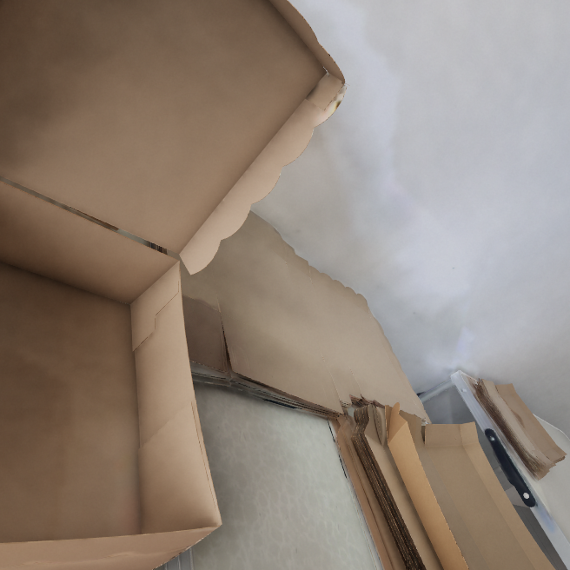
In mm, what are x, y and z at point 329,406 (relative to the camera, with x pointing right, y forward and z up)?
(49, 543, -136)

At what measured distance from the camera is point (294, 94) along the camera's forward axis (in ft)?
1.021

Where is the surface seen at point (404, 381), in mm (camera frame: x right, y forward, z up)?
(216, 836, -161)

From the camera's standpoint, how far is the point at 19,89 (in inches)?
8.89

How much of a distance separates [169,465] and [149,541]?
6.1cm

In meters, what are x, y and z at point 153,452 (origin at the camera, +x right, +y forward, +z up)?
(-0.092, 0.300, -0.107)

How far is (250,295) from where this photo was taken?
54.6 centimetres

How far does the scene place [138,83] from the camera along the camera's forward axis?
25.4 cm

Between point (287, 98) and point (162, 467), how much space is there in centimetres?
27.8

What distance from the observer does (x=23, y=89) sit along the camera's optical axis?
0.744 ft

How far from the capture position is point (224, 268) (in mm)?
532

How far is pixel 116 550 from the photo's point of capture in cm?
22.1

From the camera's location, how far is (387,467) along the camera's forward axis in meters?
0.555

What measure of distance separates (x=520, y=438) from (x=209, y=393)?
1.171m

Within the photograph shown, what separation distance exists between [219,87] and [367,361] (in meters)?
0.571

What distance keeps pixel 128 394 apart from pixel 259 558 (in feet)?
0.517

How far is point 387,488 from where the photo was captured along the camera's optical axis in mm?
519
